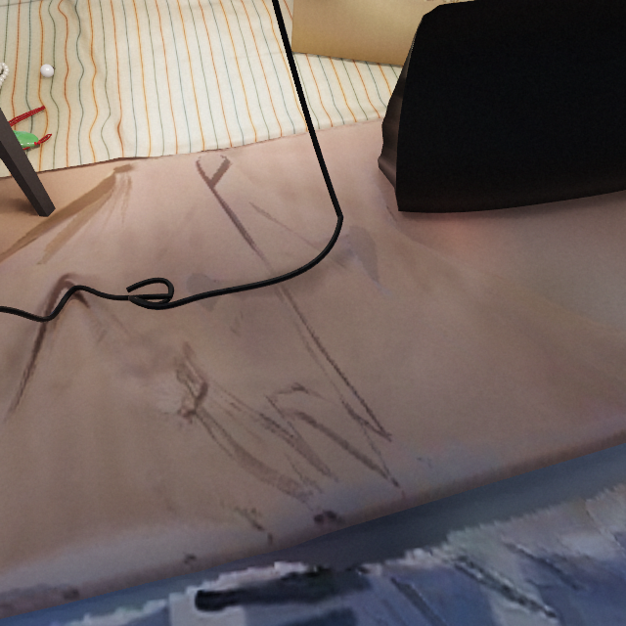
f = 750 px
Measured in 3D, the distance from the spot at pixel (x=540, y=46) to the spot at pixel (x=574, y=117) is two inches.
Between the spot at pixel (x=589, y=47) and the spot at pixel (x=491, y=183), the distance is four inches.
Of the spot at pixel (x=491, y=183) and the spot at pixel (x=335, y=24), the lower depth value goes to the spot at pixel (x=491, y=183).
